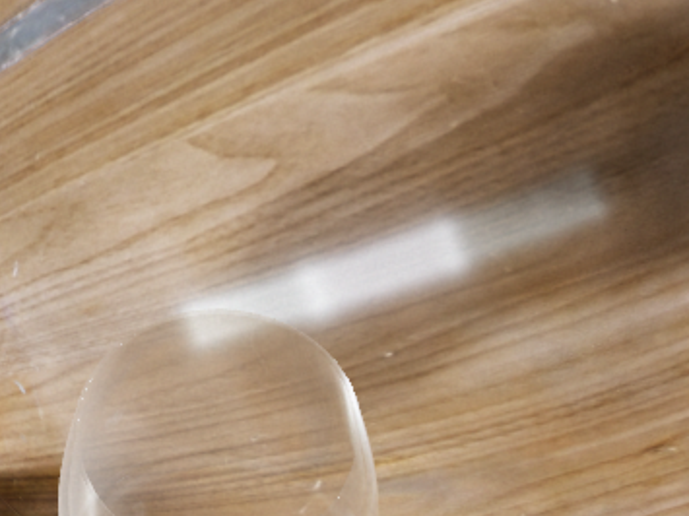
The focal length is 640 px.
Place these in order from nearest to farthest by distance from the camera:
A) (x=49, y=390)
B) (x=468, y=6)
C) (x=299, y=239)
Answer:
(x=468, y=6) → (x=299, y=239) → (x=49, y=390)

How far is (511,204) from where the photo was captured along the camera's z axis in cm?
23.0

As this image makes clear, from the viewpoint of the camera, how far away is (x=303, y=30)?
0.230 m

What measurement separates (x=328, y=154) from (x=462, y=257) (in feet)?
0.210

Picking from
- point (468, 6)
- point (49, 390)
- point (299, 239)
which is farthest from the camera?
point (49, 390)

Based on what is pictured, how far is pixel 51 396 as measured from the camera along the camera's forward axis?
309mm

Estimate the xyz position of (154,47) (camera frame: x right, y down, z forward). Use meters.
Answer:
(-0.077, -0.087, 0.245)

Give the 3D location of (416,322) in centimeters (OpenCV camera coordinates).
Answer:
(2.8, 2.6, 25.1)

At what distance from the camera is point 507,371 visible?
0.811 feet

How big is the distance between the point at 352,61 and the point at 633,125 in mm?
107

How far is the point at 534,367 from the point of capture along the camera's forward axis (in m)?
0.244

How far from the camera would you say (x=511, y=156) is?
0.226m

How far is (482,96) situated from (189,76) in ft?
0.381

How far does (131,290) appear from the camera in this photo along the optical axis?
0.278m

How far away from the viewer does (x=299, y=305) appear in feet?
0.854

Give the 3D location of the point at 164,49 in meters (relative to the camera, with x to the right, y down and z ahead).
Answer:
(-0.073, -0.085, 0.244)

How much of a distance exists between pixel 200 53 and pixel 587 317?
18.3cm

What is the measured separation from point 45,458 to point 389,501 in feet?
0.633

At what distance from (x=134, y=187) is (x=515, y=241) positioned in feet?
0.521

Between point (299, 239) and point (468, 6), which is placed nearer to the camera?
point (468, 6)

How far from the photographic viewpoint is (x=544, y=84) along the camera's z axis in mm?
216

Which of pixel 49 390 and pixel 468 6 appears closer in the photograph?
pixel 468 6
